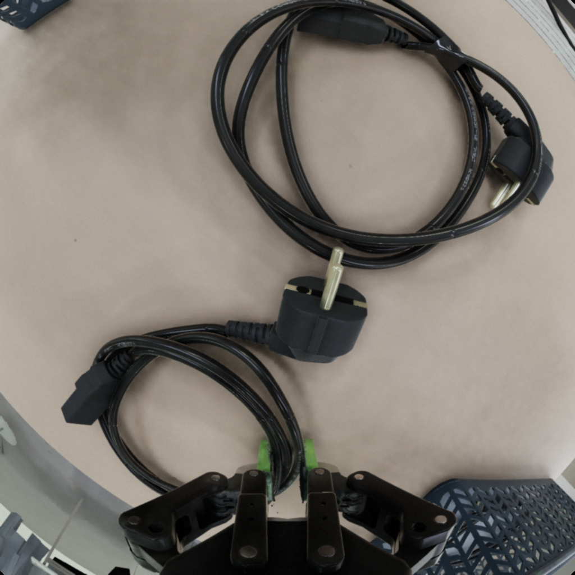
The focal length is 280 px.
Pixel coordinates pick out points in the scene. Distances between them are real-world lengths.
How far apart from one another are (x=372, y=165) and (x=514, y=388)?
201 mm

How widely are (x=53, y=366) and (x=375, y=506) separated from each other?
0.233 metres

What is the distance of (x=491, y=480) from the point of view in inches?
6.99

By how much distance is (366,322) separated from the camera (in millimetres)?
146

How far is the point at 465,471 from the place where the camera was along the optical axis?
0.584 feet

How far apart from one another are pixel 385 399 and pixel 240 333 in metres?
0.100

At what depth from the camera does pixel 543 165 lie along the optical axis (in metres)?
0.091

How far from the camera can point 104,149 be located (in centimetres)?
12.5

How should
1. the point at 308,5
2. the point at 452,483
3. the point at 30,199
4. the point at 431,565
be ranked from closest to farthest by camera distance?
the point at 431,565 < the point at 308,5 < the point at 30,199 < the point at 452,483

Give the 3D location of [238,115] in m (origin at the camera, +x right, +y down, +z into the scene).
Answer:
(-0.021, -0.075, 0.104)

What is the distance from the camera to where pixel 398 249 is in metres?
0.129

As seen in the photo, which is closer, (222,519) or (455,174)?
(222,519)

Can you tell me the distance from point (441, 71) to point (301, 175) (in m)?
0.119

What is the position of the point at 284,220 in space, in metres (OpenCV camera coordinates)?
(-0.001, -0.029, 0.119)

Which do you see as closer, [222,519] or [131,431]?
[222,519]

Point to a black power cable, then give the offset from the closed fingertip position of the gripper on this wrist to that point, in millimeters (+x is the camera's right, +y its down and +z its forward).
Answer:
(306, 308), offset (8, -100, -52)

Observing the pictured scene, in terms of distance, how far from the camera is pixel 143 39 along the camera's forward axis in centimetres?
10.9

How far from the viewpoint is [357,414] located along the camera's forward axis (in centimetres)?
15.9
